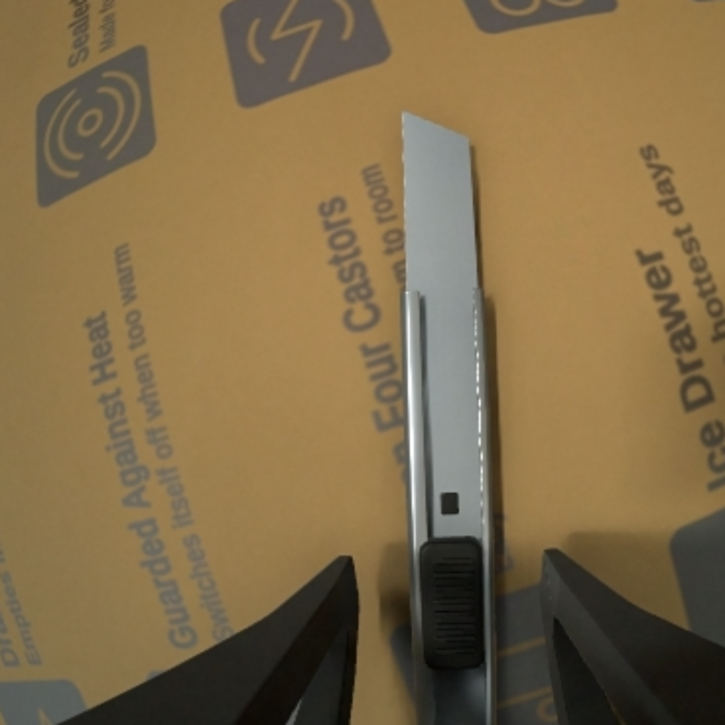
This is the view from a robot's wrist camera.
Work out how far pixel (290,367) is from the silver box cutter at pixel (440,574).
The direct distance between pixel (290,367) and the silver box cutter at pixel (440,574) works out to 5.8 cm.
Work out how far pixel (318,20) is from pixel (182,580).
The direct distance between pixel (318,20) and pixel (182,580) works out to 15.7 cm.
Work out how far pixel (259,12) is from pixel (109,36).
The direct distance between pixel (259,12) and pixel (109,36) works out to 5.6 cm.
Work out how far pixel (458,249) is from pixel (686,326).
The direct distance between pixel (458,249) and pixel (686,326) works out to 5.8 cm.
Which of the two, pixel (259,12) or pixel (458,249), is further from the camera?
For pixel (259,12) versus pixel (458,249), the deeper object is pixel (259,12).
